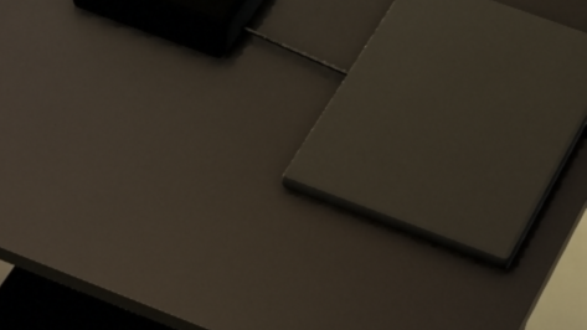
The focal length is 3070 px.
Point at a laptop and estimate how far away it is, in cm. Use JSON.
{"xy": [499, 99], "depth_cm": 299.2}
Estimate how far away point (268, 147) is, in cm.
295.8
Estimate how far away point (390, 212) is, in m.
2.87
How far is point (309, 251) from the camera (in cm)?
285.5
